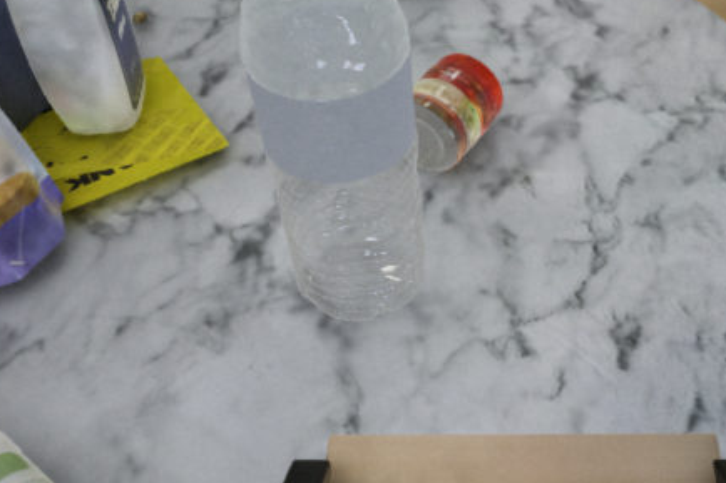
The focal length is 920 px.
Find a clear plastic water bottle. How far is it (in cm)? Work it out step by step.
Pixel: (353, 249)
Opposite edges: (261, 133), (414, 117)
Size in pixels = √((414 - 261)² + (133 - 117)²) = 154 px
True size ≈ 6.0 cm
Depth = focal length × true size / size in pixels = 920 × 6.0 / 154 = 35.8 cm
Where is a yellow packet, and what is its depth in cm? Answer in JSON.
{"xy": [129, 149], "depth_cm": 50.9}
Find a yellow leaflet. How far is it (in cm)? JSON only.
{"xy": [86, 186], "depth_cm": 49.0}
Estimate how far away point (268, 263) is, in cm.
46.2
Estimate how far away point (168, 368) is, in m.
0.42
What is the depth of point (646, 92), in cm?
54.4
